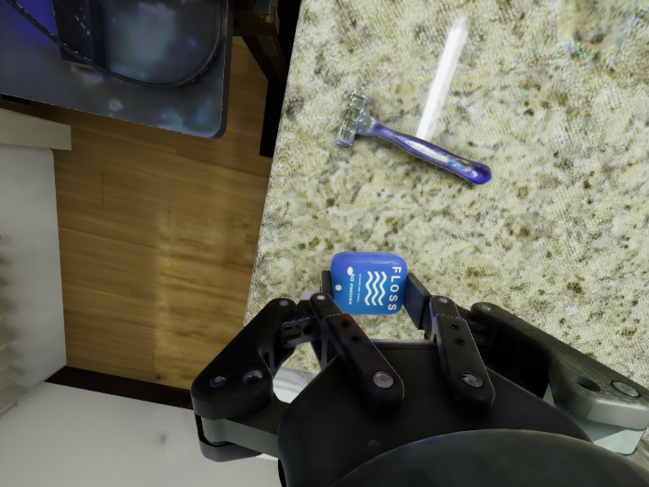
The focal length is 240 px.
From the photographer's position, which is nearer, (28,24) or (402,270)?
(402,270)

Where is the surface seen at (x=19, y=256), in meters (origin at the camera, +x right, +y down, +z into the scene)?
(-1.290, 0.055, 0.999)

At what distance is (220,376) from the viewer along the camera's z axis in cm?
7.3

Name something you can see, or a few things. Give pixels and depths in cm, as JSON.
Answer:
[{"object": "purple-blue razor", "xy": [419, 150], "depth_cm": 16.9}, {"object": "blue dental floss container", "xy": [374, 295], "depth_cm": 16.0}, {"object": "black cable", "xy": [216, 45], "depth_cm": 25.8}]

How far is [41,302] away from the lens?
1.129m

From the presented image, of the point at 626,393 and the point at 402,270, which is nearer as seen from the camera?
the point at 626,393

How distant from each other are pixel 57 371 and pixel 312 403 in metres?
2.024

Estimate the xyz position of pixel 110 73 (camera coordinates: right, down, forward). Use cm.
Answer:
(-22.6, -17.9, 24.9)

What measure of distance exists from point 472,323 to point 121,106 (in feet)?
1.348

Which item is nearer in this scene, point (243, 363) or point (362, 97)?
point (243, 363)

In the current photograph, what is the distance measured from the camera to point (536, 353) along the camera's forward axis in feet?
0.302

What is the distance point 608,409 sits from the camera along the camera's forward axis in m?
0.068

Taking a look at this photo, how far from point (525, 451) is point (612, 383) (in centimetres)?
7.5

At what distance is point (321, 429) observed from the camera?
0.199 feet

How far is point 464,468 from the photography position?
0.032m

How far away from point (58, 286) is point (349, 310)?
1.710 metres

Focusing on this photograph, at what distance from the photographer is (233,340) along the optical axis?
0.089 m

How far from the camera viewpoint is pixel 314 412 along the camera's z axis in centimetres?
6.5
